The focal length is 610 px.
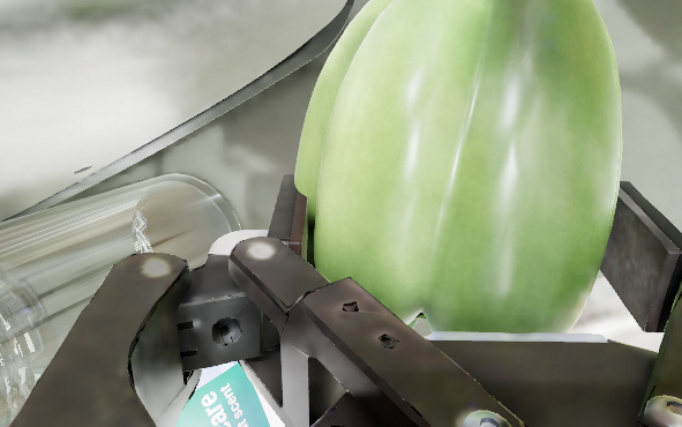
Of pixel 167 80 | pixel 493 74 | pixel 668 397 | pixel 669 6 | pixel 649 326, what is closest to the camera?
pixel 668 397

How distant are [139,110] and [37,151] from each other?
0.03 metres

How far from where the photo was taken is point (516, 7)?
114 mm

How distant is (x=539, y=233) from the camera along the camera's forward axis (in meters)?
0.11

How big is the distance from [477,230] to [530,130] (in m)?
0.02

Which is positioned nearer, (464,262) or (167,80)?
(464,262)

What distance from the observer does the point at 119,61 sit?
151 millimetres

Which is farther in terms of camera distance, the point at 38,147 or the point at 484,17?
the point at 38,147

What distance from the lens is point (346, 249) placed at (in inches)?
4.76

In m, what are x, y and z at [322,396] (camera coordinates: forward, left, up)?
(0.100, 0.003, -0.030)

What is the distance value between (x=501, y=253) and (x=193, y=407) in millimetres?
131

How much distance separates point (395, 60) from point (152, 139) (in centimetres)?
18.2

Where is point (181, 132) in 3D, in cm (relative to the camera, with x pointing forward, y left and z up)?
(27.5, 7.1, 3.6)

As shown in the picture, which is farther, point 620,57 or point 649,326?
point 620,57

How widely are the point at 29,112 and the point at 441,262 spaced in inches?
4.34

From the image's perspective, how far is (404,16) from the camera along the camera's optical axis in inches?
4.53

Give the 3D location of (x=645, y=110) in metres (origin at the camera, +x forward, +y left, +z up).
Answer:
(0.225, -0.114, 0.039)

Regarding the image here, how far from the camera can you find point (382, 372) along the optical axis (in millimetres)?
80

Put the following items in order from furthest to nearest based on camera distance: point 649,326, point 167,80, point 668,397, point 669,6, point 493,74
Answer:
point 669,6 > point 167,80 > point 649,326 > point 493,74 > point 668,397

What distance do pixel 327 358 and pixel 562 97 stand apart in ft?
0.21

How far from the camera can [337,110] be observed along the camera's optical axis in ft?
0.40

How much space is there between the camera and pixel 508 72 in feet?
0.36

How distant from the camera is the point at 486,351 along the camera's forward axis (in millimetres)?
95
